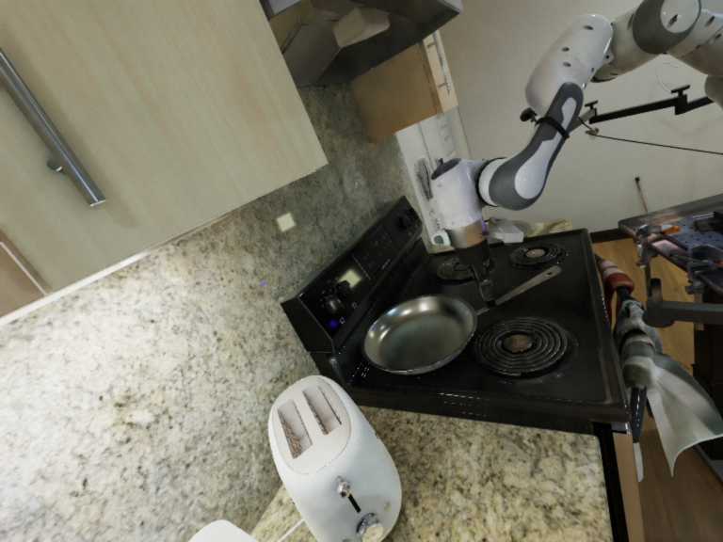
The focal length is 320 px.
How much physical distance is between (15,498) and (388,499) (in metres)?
0.507

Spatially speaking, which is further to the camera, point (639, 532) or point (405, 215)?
point (405, 215)

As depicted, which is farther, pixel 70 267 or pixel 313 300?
pixel 313 300

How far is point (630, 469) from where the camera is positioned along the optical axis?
1.833ft

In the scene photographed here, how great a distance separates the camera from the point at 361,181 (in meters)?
1.174

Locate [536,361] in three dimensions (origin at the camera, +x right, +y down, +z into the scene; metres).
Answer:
(0.366, 0.190, 0.664)

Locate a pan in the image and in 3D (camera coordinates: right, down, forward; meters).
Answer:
(406, 344), at (0.123, 0.203, 0.872)

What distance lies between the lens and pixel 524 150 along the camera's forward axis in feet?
1.946

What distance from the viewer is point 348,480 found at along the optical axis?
1.595 ft

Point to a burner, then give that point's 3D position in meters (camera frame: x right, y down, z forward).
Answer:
(498, 329), at (0.343, 0.147, 0.795)

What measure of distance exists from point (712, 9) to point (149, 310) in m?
1.178

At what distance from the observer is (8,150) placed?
22.1cm

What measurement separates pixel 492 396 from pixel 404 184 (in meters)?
1.074

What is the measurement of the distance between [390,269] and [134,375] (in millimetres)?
743

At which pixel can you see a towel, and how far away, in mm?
(676, 392), 684 mm

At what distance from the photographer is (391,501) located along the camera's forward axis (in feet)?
1.744

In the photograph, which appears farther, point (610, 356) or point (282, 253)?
point (282, 253)

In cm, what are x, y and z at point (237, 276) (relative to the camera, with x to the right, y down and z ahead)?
(-27.1, 1.1, 69.4)

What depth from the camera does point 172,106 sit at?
321 mm

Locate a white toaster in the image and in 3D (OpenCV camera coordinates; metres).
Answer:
(313,461), at (-0.076, 0.300, 0.499)

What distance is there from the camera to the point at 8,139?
0.222 m
